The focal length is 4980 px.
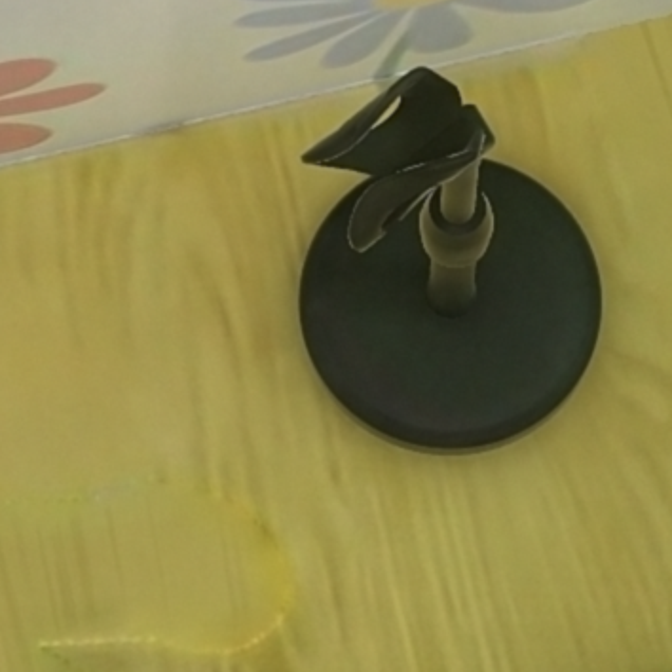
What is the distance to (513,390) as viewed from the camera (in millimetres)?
1780

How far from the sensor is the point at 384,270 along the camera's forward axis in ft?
5.868

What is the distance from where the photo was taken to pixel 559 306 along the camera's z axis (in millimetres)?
1787

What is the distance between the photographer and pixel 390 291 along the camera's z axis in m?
1.787

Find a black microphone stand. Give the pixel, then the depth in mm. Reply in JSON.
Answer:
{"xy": [505, 293], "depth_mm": 1786}

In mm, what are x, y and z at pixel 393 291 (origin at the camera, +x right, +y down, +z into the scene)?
(21, -16, 1787)

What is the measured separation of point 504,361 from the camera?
178.1 centimetres

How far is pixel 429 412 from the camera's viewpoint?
1.778m

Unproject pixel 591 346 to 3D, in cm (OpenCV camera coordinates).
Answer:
(9.2, 0.4, 178.9)

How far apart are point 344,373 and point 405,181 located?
24.6cm

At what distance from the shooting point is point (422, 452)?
179.4 cm

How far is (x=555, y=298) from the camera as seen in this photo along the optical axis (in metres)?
1.787
